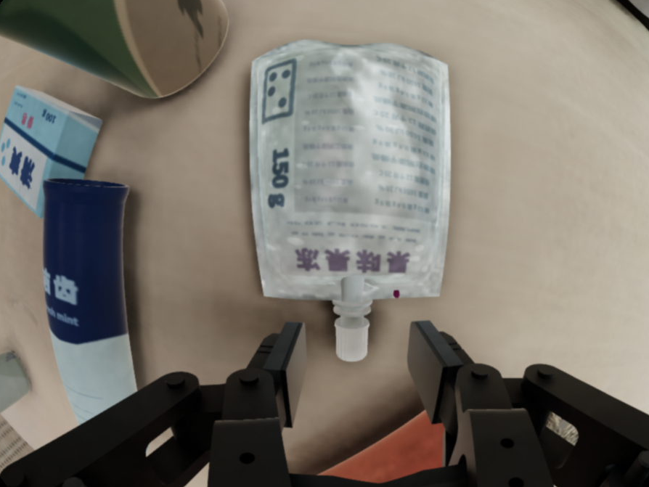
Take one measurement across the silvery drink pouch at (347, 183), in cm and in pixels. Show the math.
Physical size ≈ 8.2 cm
Edge pixels: (250, 183), (450, 183)
Size in the image = 450 - 250 = 200 px
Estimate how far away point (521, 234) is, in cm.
12.3
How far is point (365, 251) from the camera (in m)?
0.106
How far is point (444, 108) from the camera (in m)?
0.105
